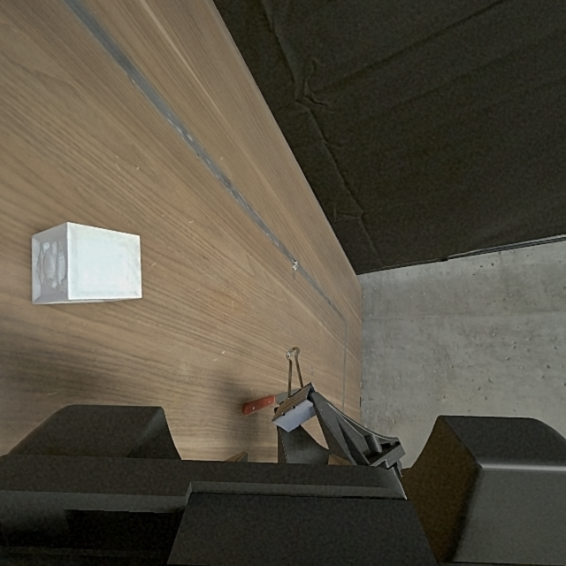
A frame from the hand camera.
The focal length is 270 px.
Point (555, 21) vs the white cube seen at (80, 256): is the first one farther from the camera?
Yep
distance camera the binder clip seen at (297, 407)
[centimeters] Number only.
27.9
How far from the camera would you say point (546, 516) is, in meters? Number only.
0.043
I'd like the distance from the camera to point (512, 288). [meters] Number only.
0.975
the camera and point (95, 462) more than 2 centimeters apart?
Yep
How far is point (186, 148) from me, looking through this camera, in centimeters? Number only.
35.8
